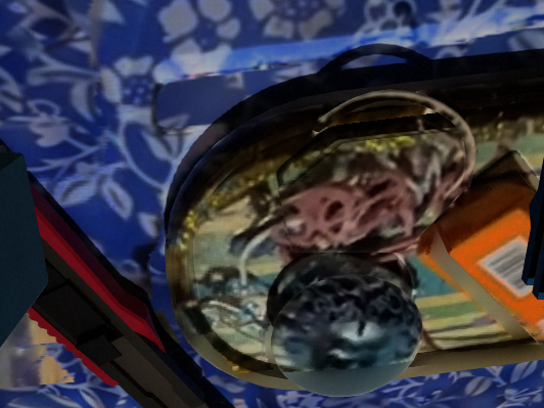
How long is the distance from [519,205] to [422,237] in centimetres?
3.7

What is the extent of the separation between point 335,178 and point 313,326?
5.2 cm

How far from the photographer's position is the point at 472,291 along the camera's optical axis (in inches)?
8.40

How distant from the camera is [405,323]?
18.7 cm

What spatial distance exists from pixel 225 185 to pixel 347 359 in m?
0.071

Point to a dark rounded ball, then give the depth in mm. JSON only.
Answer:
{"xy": [352, 343], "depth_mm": 183}

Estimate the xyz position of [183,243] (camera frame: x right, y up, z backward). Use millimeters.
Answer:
(-28, -13, -181)

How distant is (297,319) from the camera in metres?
0.186

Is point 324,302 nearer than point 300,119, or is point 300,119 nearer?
point 300,119

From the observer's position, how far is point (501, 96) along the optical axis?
6.31 inches

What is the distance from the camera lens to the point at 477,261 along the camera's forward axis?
18.1cm

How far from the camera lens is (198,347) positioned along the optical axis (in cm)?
20.7

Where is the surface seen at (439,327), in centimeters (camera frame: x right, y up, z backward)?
(6.7, -5.0, -22.3)

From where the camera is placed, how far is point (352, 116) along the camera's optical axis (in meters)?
0.160

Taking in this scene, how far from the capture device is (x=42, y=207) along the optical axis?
0.582ft

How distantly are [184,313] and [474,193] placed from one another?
0.108 meters

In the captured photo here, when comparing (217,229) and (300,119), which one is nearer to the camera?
(300,119)
